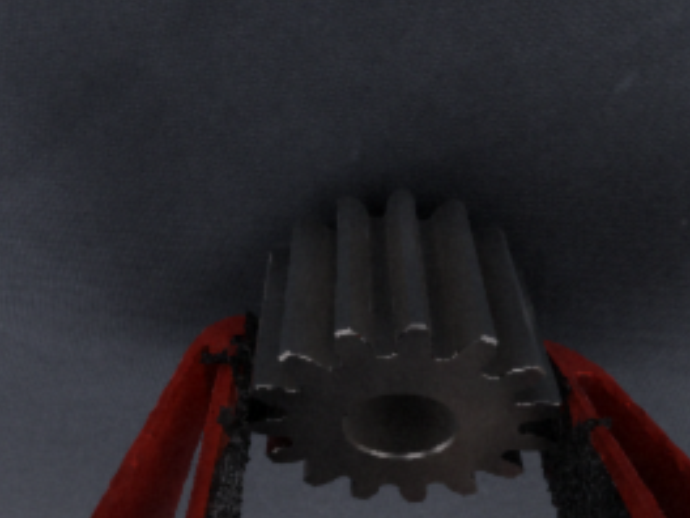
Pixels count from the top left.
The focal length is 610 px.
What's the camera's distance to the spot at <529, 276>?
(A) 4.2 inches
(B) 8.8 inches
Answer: (A)
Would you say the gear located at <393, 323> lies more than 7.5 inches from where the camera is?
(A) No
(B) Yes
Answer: (A)
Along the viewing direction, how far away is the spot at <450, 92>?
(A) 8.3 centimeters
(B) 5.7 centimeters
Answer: (A)
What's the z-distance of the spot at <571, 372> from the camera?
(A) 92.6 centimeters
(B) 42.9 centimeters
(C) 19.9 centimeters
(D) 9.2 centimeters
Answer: (D)
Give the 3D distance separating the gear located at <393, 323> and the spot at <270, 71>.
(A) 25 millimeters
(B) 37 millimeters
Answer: (B)
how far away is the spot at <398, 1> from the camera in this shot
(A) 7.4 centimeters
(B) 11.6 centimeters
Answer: (A)
